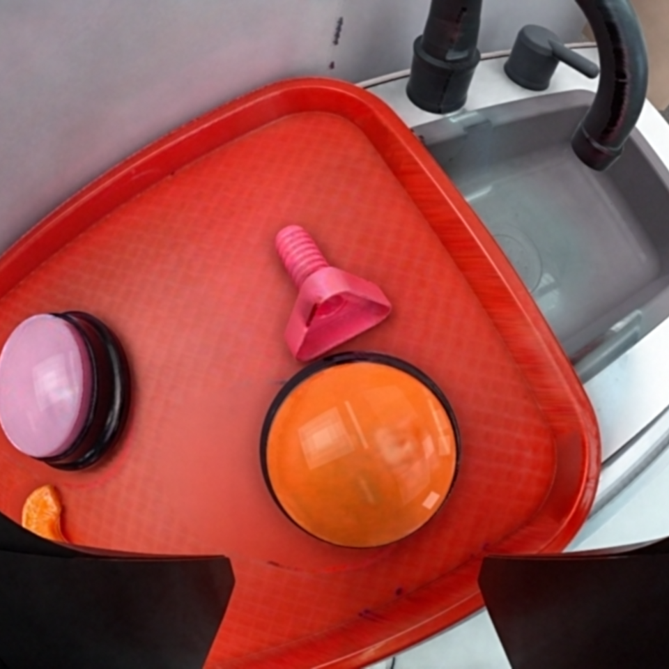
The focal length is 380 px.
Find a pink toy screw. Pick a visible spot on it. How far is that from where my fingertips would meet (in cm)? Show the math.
Where the fingertips would meet: at (356, 575), depth ≈ 9.6 cm
Pink toy screw: at (326, 302), depth ≈ 17.2 cm
Forward = object depth - fingertip depth = 17.2 - 9.6 = 7.6 cm
Right of the fingertips ≈ -1.3 cm
Down from the fingertips ≈ -8.4 cm
Total distance = √(forward² + right² + down²) = √(7.6² + (-1.3)² + (-8.4)²) = 11.4 cm
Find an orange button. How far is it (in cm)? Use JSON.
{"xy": [387, 465], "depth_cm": 12.7}
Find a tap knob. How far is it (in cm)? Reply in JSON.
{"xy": [541, 63], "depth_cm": 19.8}
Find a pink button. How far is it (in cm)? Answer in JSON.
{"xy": [37, 375], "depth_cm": 13.4}
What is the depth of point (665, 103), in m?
0.219
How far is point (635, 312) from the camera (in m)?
0.186
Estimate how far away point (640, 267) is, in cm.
25.5
